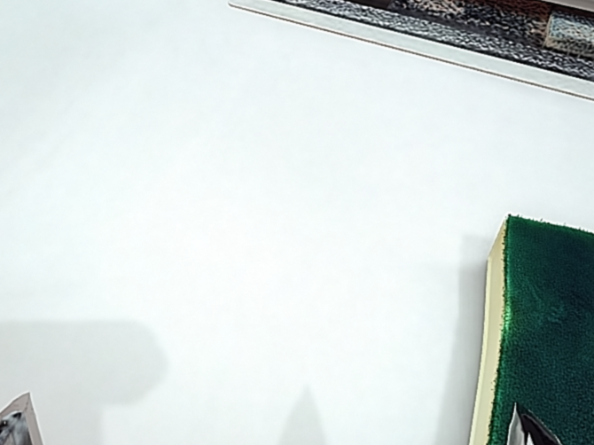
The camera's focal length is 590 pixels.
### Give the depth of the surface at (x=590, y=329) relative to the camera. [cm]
The depth is 19.5 cm.

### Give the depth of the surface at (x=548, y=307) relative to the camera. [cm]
The depth is 20.0 cm.

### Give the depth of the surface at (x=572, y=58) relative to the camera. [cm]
The depth is 31.5 cm.

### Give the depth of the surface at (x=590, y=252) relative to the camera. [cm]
The depth is 21.1 cm.

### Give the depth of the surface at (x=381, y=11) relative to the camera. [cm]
The depth is 34.1 cm.

